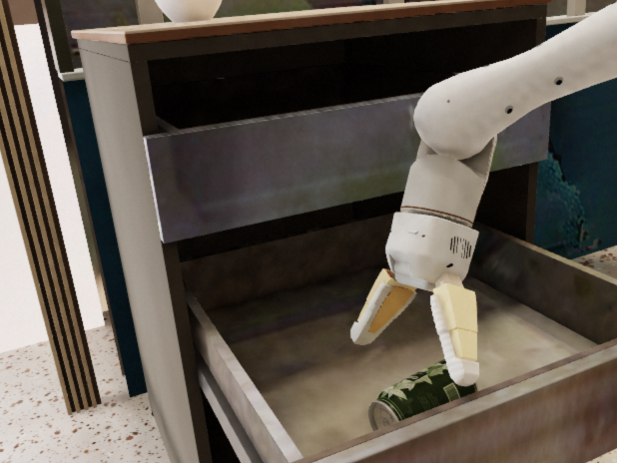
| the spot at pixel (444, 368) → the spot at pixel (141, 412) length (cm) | 96 |
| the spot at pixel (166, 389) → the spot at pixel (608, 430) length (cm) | 68 |
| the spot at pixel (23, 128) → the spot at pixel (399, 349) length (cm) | 88 |
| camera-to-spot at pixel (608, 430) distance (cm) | 66 |
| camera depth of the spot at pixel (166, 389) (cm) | 103 |
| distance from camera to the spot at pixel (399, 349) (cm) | 86 |
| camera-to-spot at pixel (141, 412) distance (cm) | 143 |
